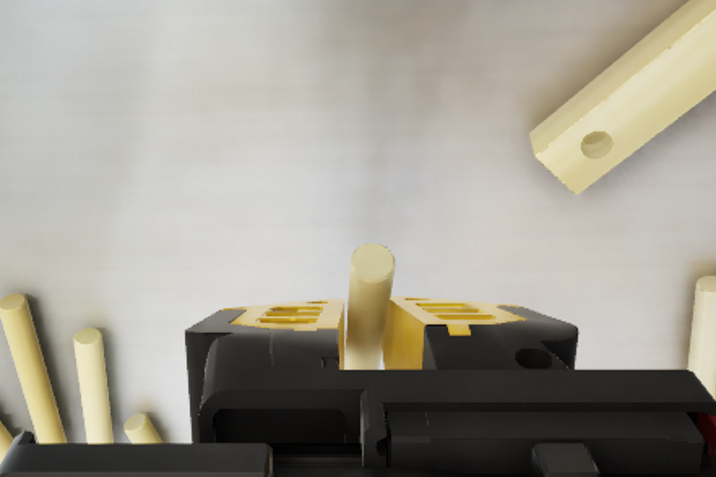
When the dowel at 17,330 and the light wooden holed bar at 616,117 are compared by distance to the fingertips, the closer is the light wooden holed bar.
